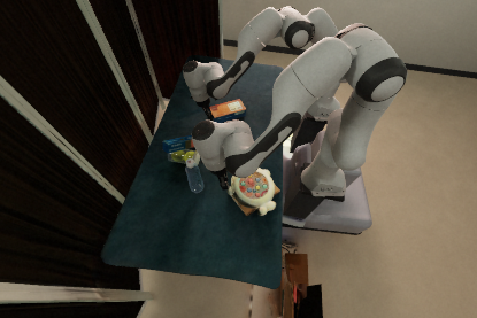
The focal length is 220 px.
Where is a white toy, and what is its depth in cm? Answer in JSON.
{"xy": [259, 198], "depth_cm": 95.8}
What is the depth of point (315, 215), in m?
1.401
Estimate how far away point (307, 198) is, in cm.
111.6
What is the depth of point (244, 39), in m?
0.863
